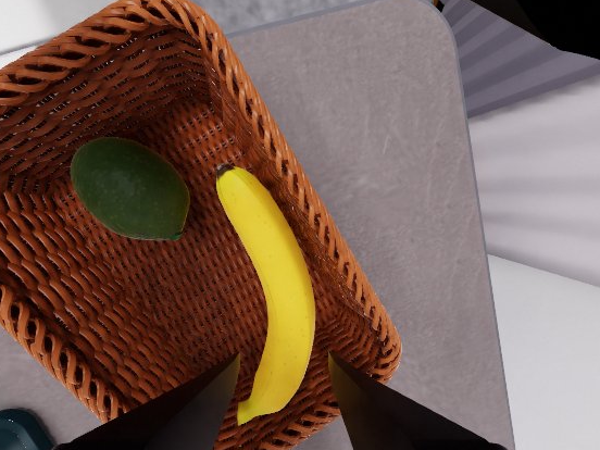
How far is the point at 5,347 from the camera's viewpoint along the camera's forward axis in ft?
0.543

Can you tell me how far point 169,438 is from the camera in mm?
65

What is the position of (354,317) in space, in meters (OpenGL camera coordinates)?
(0.047, -0.082, -0.192)

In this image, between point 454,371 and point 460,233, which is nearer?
point 460,233

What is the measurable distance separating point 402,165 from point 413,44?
10.8 cm

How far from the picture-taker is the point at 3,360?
0.548ft

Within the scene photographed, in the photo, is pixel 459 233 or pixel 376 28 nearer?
pixel 376 28

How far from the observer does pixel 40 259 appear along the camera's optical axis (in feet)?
0.422

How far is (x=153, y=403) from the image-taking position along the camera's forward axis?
0.073 metres

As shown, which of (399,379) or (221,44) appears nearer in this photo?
(221,44)

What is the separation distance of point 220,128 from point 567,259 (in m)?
1.273

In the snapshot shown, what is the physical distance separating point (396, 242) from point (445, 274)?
0.234 feet

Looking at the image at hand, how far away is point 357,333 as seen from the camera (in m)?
0.190

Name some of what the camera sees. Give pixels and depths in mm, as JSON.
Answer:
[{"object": "yellow banana", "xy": [267, 232], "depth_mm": 143}, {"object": "green avocado", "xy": [101, 178], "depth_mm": 102}]

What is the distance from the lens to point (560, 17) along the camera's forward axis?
0.010 meters

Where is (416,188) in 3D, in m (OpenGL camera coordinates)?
(0.115, 0.039, -0.210)

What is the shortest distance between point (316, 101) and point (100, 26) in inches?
5.68

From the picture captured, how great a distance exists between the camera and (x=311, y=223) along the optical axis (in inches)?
5.21
